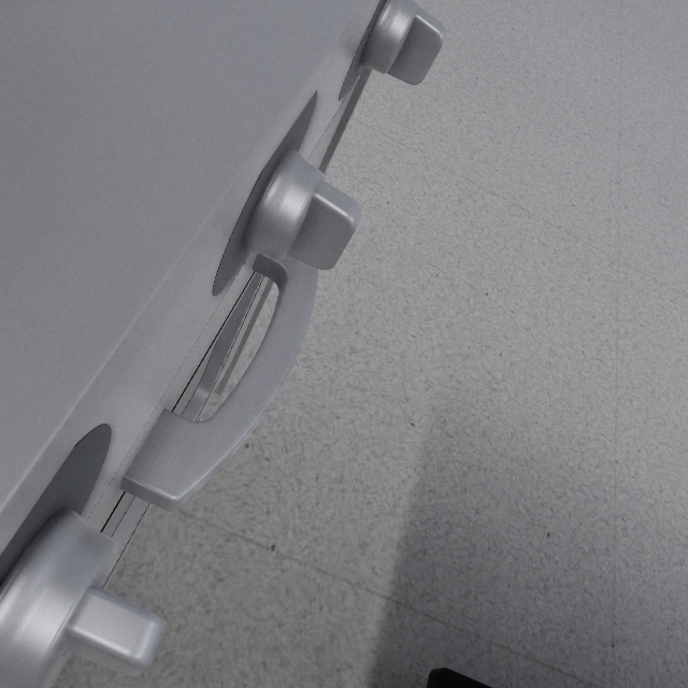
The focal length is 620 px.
Q1. For this image, determine the depth of the oven knob at (51, 617). Measure in m. Return JSON.
A1. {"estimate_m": 0.087}

Q2. What's the depth of the surface at (401, 126) in this frame? Measure in m. Return JSON.
A2. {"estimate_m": 0.938}

Q3. What's the distance from my viewpoint to the surface at (687, 478)? Measure in m. Return JSON.
A3. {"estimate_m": 0.782}

Q4. what is distance of the surface at (572, 500) to the camera
Measure in m. Return JSON.
A4. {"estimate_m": 0.698}

Q5. Depth-wise, which is further back, the surface at (532, 358) or the surface at (656, 589)? Return JSON.
A5. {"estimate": "surface at (532, 358)"}

Q6. Work out how far the surface at (584, 624) is from the camera's viewpoint. Measure in m. Return JSON.
A6. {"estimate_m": 0.625}

Q7. At what distance from the camera does the surface at (622, 200) appear? Measure in m. Return JSON.
A7. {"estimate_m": 1.062}

Q8. Can you measure the oven knob at (51, 617) to the surface at (532, 358)? Measure in m. Return JSON.
A8. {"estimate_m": 0.758}

